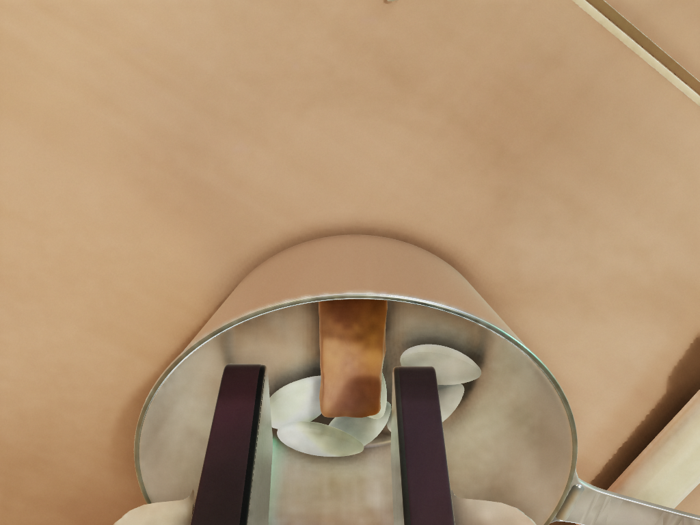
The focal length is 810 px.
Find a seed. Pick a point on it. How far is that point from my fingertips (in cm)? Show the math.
Where the fingertips would meet: at (328, 407), depth ≈ 13.7 cm
Seed: at (313, 435), depth ≈ 15.9 cm
Forward = object depth - fingertip depth = 15.9 - 13.7 = 2.2 cm
Right of the fingertips ≈ -0.4 cm
Down from the fingertips ≈ 0.9 cm
Distance = √(forward² + right² + down²) = √(2.2² + (-0.4)² + 0.9²) = 2.4 cm
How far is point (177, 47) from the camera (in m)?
0.13
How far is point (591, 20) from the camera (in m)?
0.12
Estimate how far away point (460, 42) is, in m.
0.13
